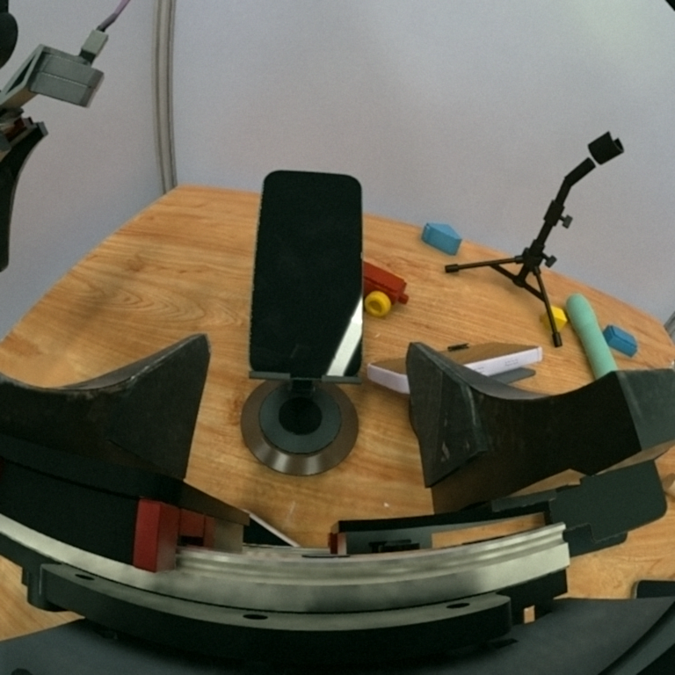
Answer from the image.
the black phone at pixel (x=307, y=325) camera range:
0.204 metres.
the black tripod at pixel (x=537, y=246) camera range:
0.376 metres.
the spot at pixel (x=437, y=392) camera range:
0.109 metres.
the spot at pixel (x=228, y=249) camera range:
0.419 metres.
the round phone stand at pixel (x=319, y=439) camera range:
0.243 metres.
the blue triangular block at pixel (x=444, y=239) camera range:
0.481 metres.
